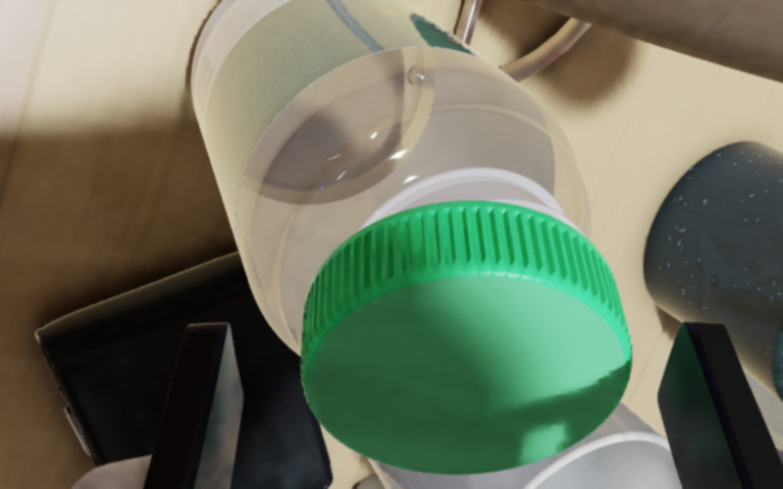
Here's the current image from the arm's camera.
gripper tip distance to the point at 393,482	15.7cm
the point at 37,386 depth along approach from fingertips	8.1cm
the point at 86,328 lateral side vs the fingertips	Left
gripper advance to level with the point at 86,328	8.0cm
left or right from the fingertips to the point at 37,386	Left
